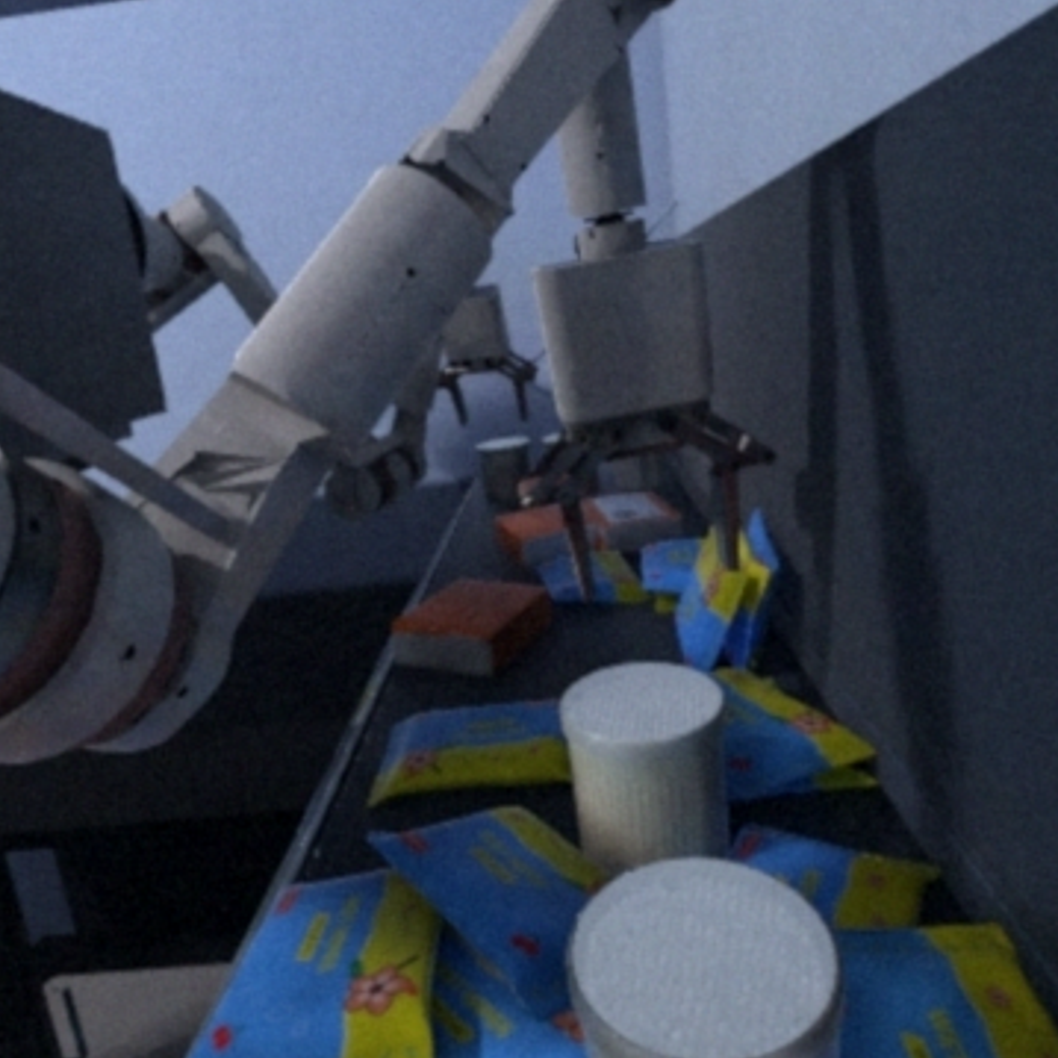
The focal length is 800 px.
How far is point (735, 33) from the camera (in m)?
0.799
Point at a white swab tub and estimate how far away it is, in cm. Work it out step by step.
Pixel: (729, 953)
Opposite edges: (569, 978), (842, 978)
Size in the image = 842 - 569 = 273 px
True size: about 7.5 cm
Distance from the camera = focal length * true size / size in the image = 800 * 7.5 / 273 = 22.0 cm
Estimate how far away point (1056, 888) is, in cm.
26.6
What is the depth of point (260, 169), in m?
1.302
